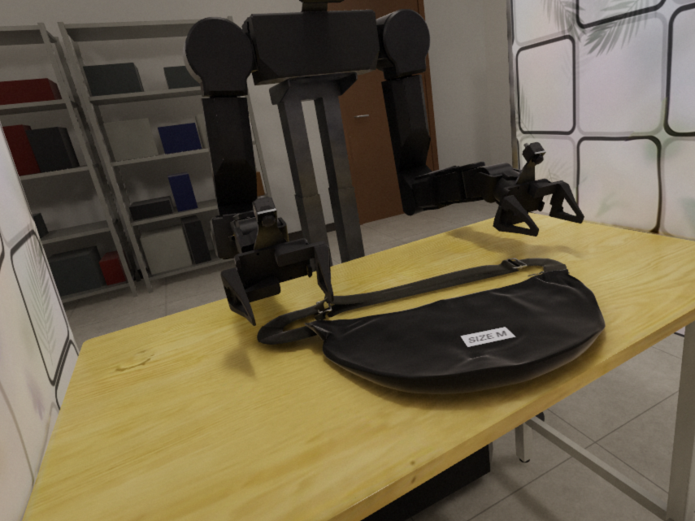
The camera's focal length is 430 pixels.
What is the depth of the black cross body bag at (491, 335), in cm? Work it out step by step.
Actual size: about 33.3 cm
Endpoints: (342, 368), (600, 311)
Size in the image = sqrt((600 - 342)^2 + (368 - 311)^2) = 264 px
Distance from the camera = focal length * actual size / size in the image = 430 * 33.3 / 264 = 54.2 cm
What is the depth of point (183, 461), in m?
0.414
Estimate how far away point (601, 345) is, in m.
0.504
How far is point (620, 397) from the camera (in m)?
1.476
